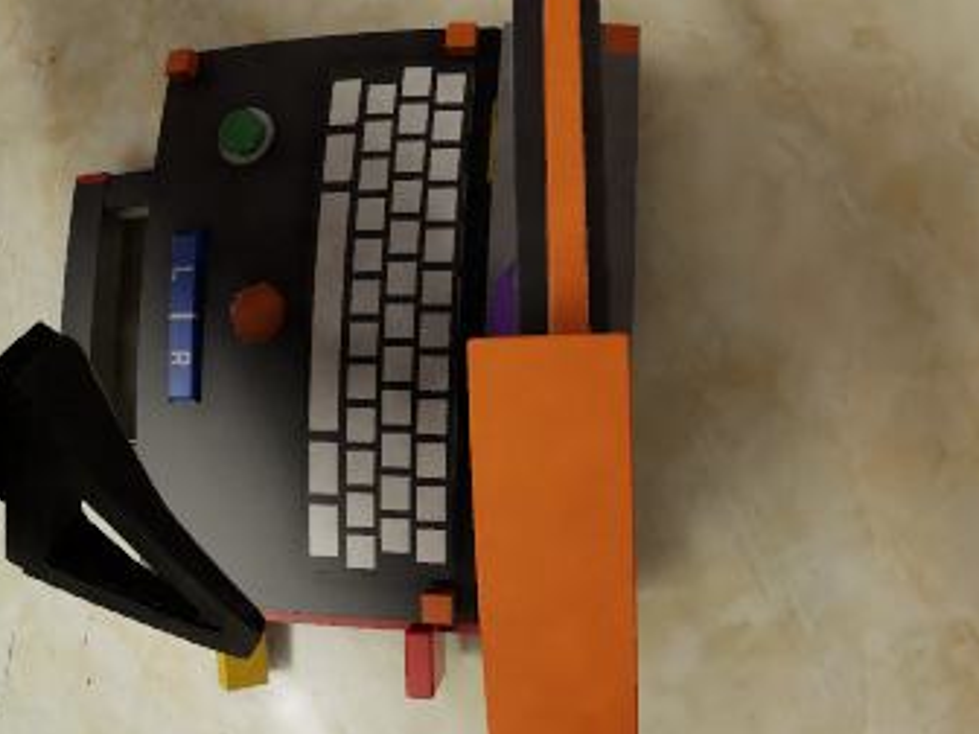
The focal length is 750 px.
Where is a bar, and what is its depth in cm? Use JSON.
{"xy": [540, 563], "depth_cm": 7.4}
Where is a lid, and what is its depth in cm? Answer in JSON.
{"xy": [581, 228], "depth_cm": 9.0}
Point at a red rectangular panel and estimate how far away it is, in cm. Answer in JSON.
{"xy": [421, 653], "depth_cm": 24.6}
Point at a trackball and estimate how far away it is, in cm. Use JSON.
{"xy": [252, 313], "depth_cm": 23.4}
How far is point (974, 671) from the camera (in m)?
0.298
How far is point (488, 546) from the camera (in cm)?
7.4
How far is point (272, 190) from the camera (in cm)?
23.7
